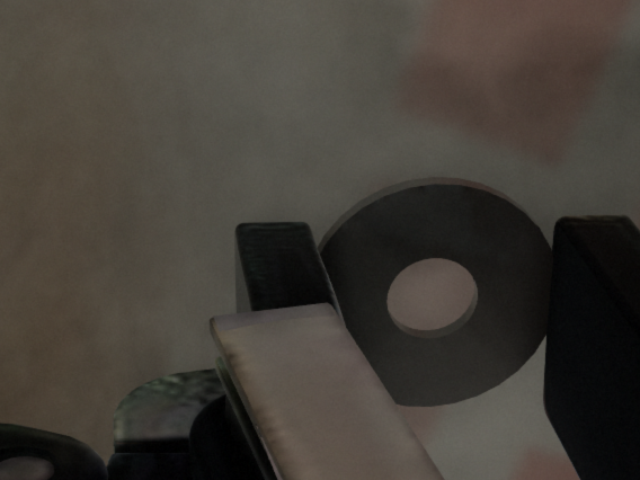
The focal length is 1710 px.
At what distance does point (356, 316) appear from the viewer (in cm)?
17.1

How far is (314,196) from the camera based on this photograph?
0.680 ft

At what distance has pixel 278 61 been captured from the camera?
0.20 meters

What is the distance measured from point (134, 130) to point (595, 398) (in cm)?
6.5

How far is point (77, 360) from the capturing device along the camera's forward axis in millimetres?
204

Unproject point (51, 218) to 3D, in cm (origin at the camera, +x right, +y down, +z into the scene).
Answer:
(-3.1, -0.2, 19.5)

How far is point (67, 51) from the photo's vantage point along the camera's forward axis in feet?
0.62

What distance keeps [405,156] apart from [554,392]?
44 millimetres

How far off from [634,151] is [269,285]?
0.248ft

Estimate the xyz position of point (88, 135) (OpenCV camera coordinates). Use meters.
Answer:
(-0.026, -0.012, 0.194)

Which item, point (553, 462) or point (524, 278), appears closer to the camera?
point (524, 278)

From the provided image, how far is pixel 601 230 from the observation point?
16.5cm

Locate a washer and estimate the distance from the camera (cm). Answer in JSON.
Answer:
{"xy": [513, 294], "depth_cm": 17.2}

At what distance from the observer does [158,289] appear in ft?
0.68

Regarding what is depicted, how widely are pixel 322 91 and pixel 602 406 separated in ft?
0.20

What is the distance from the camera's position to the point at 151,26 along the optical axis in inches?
7.53
